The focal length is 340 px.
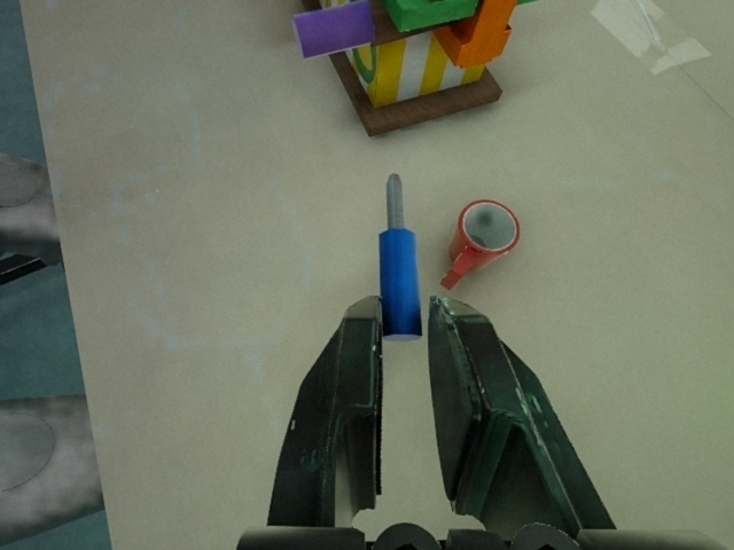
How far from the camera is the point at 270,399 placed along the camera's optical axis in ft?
0.485

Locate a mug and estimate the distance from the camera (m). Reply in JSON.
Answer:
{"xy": [471, 236], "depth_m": 0.176}

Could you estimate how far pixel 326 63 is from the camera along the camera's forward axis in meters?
0.219

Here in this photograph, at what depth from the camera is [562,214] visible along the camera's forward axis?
0.619 feet

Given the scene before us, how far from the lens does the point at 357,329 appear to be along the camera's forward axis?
7.1 cm

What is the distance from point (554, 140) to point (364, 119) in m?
0.118

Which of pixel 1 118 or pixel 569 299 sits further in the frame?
pixel 1 118

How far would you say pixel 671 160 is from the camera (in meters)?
0.206

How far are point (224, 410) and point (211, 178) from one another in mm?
121

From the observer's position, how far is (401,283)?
0.328ft

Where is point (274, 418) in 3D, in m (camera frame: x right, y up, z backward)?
(-0.040, -0.062, -0.145)

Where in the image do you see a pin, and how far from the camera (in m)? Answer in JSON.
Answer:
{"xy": [397, 268], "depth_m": 0.102}

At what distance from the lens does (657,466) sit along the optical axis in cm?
14.7

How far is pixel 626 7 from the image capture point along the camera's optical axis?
0.836ft

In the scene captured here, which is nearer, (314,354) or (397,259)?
(397,259)

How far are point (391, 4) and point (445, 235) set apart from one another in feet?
0.335

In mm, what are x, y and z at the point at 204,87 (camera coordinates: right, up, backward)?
(-99, 115, -207)

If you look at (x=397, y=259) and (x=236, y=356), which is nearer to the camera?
(x=397, y=259)

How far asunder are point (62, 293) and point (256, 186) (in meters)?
1.084
